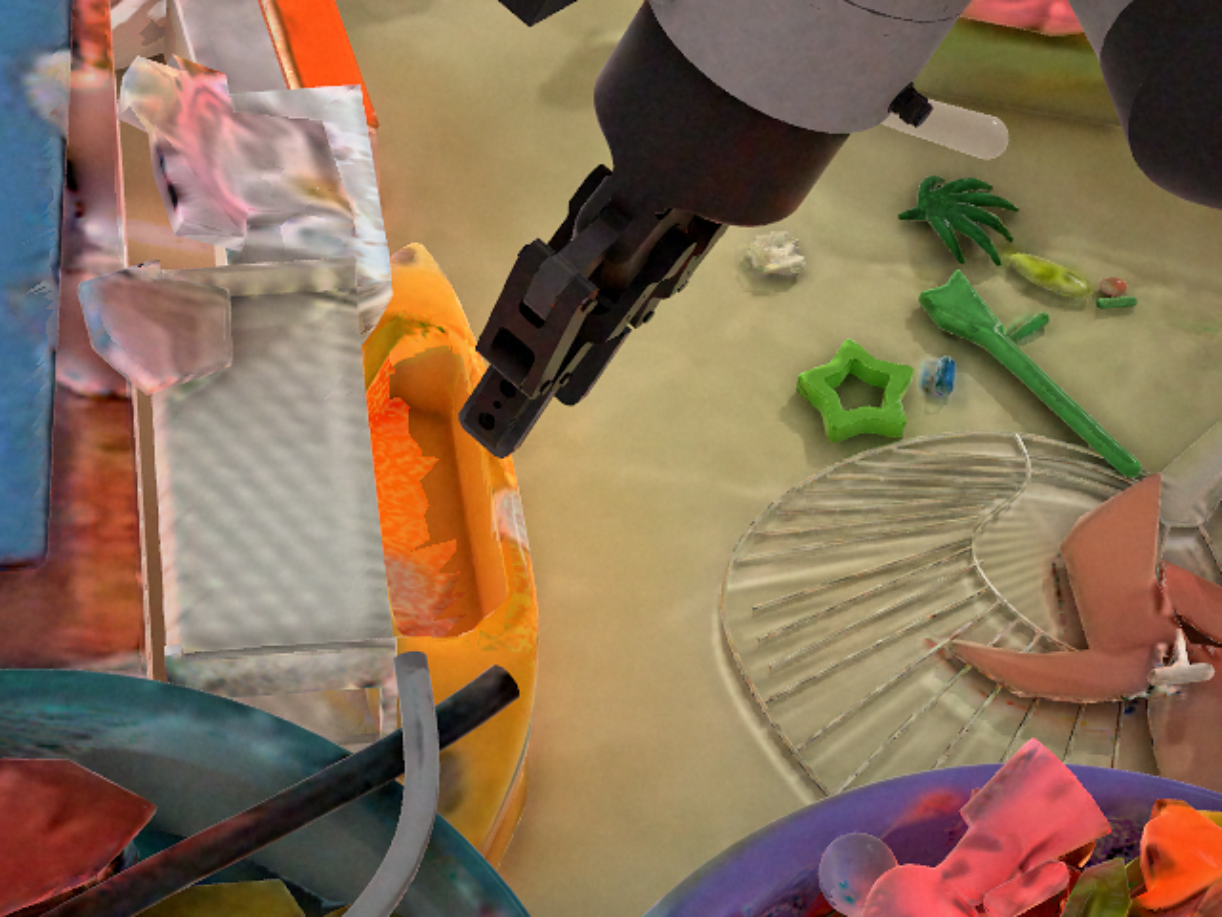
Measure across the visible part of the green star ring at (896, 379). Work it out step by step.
True span ≈ 4.3 cm
Edges: (796, 384), (900, 399)
Span in pixels = √((900 − 796)² + (399 − 384)²) = 105 px
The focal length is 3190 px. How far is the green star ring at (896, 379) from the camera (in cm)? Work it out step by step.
Depth = focal length × true span / span in pixels = 3190 × 4.3 / 105 = 130.6 cm
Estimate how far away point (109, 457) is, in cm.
111.6
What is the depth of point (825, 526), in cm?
126.2
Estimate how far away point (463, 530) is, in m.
1.24
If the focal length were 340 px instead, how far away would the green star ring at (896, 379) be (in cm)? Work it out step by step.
Depth = focal length × true span / span in pixels = 340 × 4.3 / 105 = 13.9 cm
